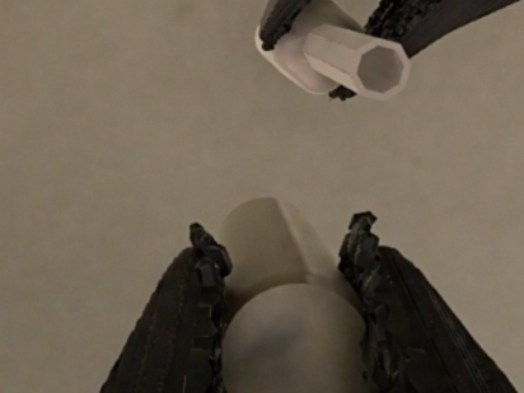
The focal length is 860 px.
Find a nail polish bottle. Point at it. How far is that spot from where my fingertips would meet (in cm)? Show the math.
Where the fingertips would meet: pixel (285, 275), depth ≈ 9.4 cm
Nail polish bottle: pixel (356, 59), depth ≈ 16.4 cm
Ahead = object depth − fingertip depth = 16.4 − 9.4 = 7.0 cm
Right of the fingertips ≈ 1.8 cm
Down from the fingertips ≈ -2.9 cm
Total distance = √(ahead² + right² + down²) = √(7.0² + 1.8² + (-2.9)²) = 7.8 cm
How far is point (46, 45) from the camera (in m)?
0.30
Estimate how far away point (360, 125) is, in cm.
33.2
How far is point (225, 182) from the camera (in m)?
0.32
